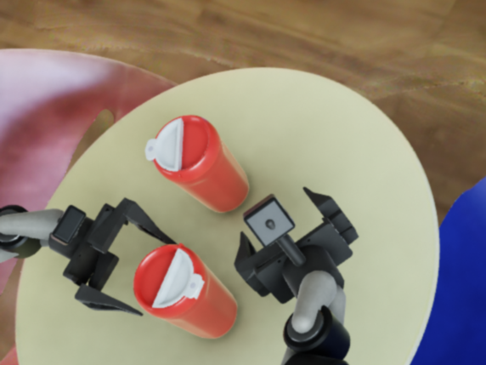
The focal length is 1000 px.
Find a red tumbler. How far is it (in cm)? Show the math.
Location: (229, 191)
Opposite edges: (197, 199), (237, 161)
Span in the image = sqrt((237 - 197)^2 + (199 - 161)^2) = 55 px
True span ≈ 7.1 cm
Depth = focal length * true span / span in the image = 1000 * 7.1 / 55 = 129.1 cm
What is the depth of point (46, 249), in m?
1.406
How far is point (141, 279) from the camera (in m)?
1.168
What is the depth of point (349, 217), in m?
1.267
